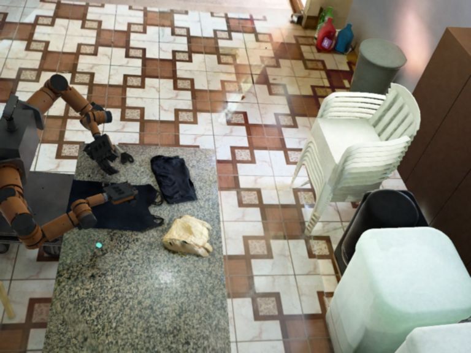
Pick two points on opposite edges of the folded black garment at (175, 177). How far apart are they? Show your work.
Actual size: about 21.8 cm
Opposite edges: (157, 184), (189, 173)
Size in pixels = sqrt((189 - 157)^2 + (184 - 173)^2) = 34 px
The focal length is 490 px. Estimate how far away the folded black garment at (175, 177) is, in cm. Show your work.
Depth = focal length * actual size / size in pixels = 490 * 21.8 / 34 = 314.2 cm
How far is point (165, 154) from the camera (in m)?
3.170
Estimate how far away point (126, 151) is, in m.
3.137
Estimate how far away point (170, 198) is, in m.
2.914
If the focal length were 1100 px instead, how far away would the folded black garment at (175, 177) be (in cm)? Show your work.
Depth = focal length * actual size / size in pixels = 1100 * 21.8 / 34 = 705.3 cm
